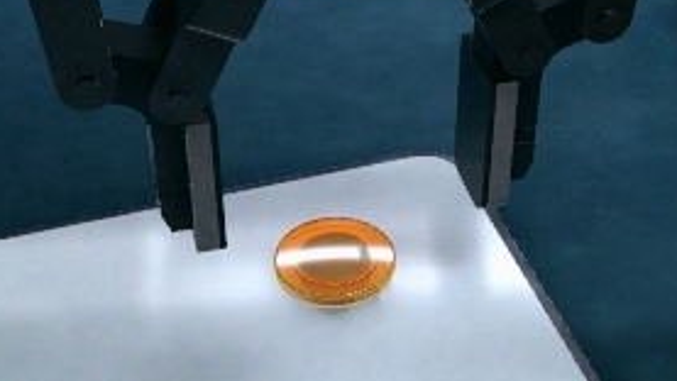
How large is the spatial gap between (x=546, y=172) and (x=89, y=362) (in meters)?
0.136

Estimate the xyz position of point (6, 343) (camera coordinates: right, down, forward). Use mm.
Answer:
(-77, 35, 341)

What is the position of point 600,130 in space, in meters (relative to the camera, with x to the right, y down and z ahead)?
(0.075, -0.017, 0.411)

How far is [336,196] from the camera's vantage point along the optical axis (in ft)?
1.249

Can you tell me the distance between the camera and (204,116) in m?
0.310

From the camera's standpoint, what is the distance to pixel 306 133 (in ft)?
1.353

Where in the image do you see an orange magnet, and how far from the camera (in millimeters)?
[314,274], 348 millimeters

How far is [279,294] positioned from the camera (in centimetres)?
35.2

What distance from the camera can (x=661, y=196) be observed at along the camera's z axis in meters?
0.387

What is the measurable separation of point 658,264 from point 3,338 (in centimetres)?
16.2

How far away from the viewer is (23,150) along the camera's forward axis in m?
0.409

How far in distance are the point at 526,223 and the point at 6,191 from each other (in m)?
0.140

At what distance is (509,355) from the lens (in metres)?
0.334

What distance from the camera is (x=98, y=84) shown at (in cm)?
29.4

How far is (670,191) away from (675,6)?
9.7 cm
